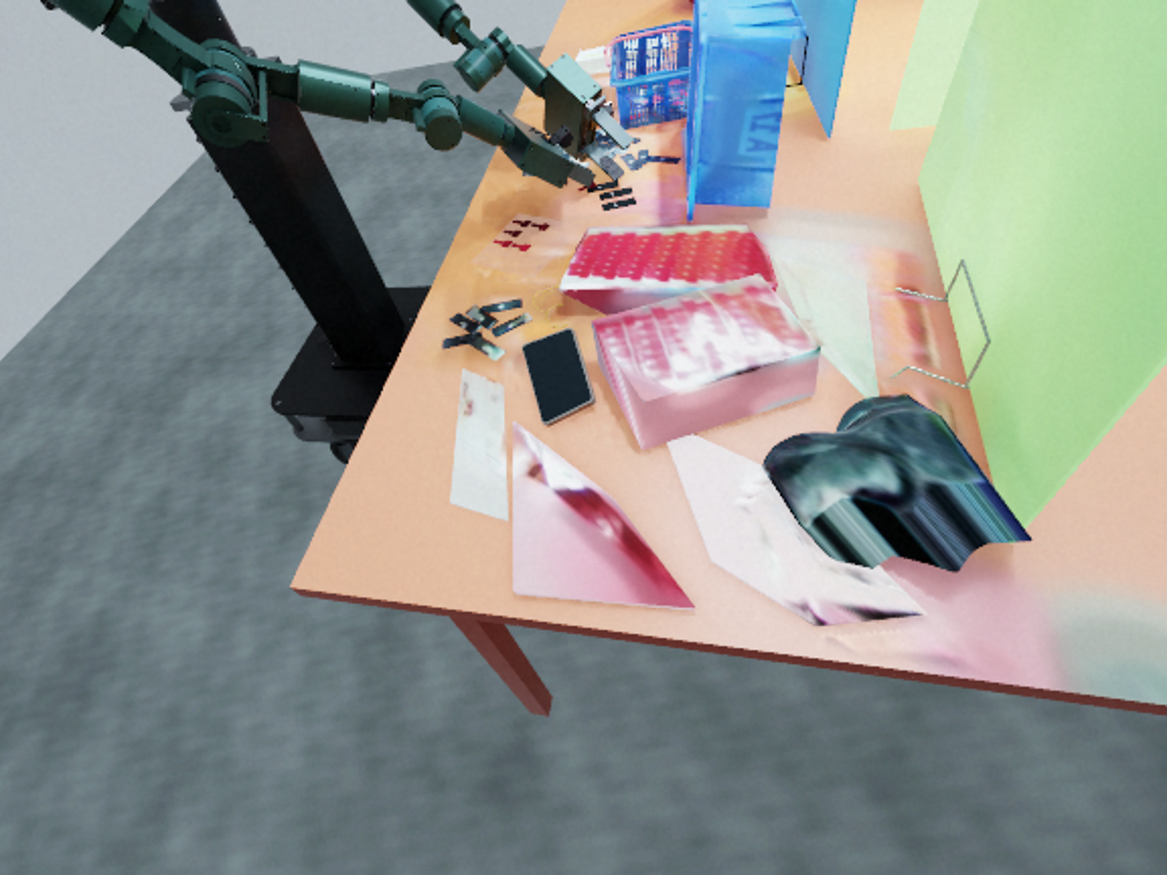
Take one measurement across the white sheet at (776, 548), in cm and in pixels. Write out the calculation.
Actual span ≈ 23.7 cm
Opposite edges: (672, 460), (863, 621)
Apparent span = √((863 - 672)² + (621 - 460)²) = 250 px
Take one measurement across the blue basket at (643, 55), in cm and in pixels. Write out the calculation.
Actual span ≈ 19.2 cm
Opposite edges: (646, 28), (664, 121)
Apparent span = √((664 - 646)² + (121 - 28)²) = 95 px
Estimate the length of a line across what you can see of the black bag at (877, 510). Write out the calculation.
Actual span ≈ 15.8 cm
Opposite edges: (822, 550), (965, 447)
Apparent span = √((965 - 822)² + (550 - 447)²) = 176 px
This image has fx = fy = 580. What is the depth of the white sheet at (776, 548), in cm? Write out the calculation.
Depth = focal length · actual span / apparent span = 580 · 23.7 / 250 = 55.0 cm
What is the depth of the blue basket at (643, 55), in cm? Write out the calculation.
Depth = focal length · actual span / apparent span = 580 · 19.2 / 95 = 117.2 cm
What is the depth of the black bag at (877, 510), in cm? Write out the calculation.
Depth = focal length · actual span / apparent span = 580 · 15.8 / 176 = 52.1 cm
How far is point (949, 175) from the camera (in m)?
0.748
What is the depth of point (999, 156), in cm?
60.7
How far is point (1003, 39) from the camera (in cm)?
61.9
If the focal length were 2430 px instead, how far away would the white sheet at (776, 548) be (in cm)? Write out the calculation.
Depth = focal length · actual span / apparent span = 2430 · 23.7 / 250 = 230.4 cm
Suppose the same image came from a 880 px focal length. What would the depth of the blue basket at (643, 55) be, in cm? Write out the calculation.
Depth = focal length · actual span / apparent span = 880 · 19.2 / 95 = 177.9 cm
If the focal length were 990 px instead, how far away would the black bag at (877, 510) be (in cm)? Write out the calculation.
Depth = focal length · actual span / apparent span = 990 · 15.8 / 176 = 88.9 cm
